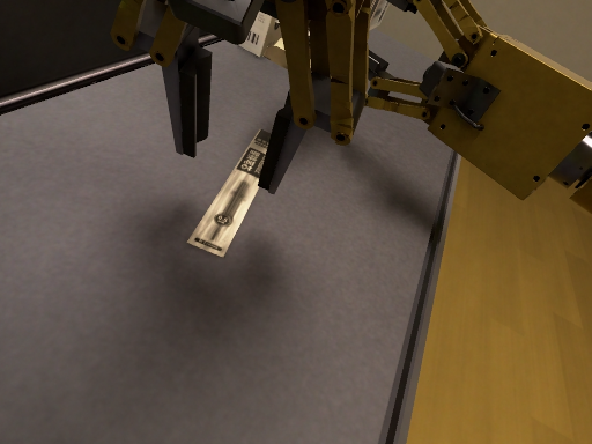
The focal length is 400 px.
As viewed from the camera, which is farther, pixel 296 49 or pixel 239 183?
pixel 239 183

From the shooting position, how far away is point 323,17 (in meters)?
0.140

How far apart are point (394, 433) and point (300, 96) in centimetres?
19.4

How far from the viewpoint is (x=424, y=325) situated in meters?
0.306

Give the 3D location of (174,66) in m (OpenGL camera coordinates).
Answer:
(-0.057, 0.072, -0.185)

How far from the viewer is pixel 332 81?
156 millimetres

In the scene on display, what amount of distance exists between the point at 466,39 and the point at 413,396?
262 millimetres

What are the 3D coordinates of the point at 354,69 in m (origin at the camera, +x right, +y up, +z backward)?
(0.026, 0.069, -0.180)

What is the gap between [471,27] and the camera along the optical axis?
292 millimetres

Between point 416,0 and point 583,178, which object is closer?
point 583,178

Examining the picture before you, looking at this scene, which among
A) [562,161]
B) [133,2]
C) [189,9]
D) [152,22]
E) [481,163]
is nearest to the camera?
[189,9]

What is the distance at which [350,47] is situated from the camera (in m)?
0.141

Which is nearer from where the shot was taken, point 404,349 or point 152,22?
point 152,22

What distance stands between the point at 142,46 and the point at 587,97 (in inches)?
10.50

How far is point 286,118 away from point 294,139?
13 millimetres

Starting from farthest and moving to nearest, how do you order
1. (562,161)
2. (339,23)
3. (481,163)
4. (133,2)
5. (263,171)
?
(481,163), (562,161), (263,171), (133,2), (339,23)

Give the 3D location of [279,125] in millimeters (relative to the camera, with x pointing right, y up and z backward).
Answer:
(-8, 47, -195)

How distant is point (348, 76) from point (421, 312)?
21.2 centimetres

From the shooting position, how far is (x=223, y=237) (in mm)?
282

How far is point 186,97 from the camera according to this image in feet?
0.660

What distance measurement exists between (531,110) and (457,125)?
0.052 metres

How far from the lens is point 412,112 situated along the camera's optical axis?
1.114 feet

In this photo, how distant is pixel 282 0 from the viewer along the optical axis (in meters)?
0.133
